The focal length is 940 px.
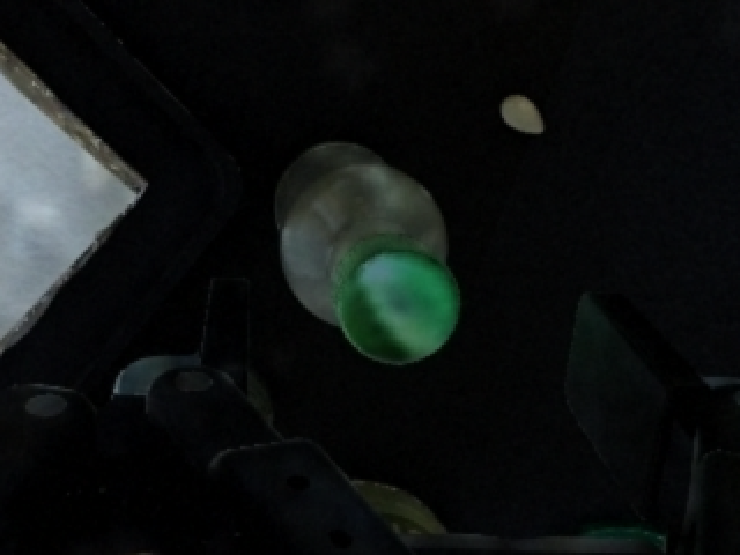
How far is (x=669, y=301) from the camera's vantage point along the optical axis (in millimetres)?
386

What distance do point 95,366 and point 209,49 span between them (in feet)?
0.405

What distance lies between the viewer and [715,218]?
0.381 meters

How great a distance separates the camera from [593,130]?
1.208 feet

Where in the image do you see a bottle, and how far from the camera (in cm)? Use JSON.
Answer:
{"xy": [317, 209], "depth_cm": 25.2}

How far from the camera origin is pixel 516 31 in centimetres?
35.7

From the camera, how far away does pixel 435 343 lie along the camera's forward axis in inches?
8.00

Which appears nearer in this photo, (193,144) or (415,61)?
(193,144)

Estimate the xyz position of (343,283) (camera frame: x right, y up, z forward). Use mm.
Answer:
(-6, -1, 199)

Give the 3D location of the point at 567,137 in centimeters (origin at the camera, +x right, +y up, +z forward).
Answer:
(7.3, 5.2, 36.8)

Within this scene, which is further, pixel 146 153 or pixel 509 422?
pixel 509 422

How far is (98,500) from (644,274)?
0.995 feet

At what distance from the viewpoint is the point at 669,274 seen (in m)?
0.384

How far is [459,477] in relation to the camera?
1.286 ft

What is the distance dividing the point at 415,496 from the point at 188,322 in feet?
0.388

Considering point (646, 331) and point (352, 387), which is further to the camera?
point (352, 387)

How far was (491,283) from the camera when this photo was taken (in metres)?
0.376

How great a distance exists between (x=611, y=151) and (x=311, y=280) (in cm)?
16.5
